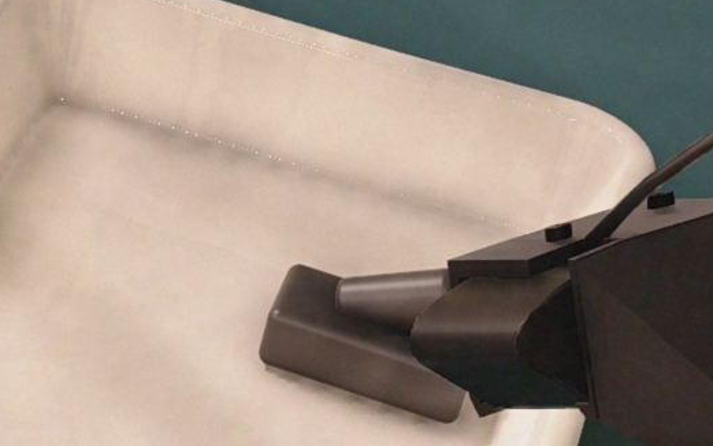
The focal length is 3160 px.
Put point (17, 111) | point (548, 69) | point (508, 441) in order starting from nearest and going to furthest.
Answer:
point (508, 441)
point (17, 111)
point (548, 69)

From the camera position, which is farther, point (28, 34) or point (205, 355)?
point (28, 34)

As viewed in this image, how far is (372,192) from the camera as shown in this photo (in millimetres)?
1046

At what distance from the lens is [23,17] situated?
1.034 meters

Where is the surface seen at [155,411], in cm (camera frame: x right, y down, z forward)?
(-5.8, 5.4, 91.0)

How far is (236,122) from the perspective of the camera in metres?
1.049

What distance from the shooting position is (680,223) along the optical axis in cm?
59.4

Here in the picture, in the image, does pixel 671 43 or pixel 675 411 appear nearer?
pixel 675 411

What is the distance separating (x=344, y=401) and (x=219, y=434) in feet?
0.150

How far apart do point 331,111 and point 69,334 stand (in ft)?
0.500

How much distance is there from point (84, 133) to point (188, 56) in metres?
0.043

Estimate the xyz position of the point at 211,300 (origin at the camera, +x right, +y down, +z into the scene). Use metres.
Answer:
(-0.044, 0.024, 0.964)

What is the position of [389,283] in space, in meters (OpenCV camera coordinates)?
(0.010, 0.018, 0.935)

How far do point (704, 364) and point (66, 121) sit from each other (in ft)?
1.649

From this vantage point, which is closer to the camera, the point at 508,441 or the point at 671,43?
the point at 508,441

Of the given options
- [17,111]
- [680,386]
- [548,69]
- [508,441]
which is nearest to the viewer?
[680,386]

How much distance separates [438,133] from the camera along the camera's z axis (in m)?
1.041

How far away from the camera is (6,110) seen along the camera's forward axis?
1.016m

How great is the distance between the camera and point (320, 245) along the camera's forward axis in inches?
39.81

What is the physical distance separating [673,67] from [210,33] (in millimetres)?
215

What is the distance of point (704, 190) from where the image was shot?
1104 millimetres

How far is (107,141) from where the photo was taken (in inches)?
40.87

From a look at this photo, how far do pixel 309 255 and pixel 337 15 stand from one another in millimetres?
178
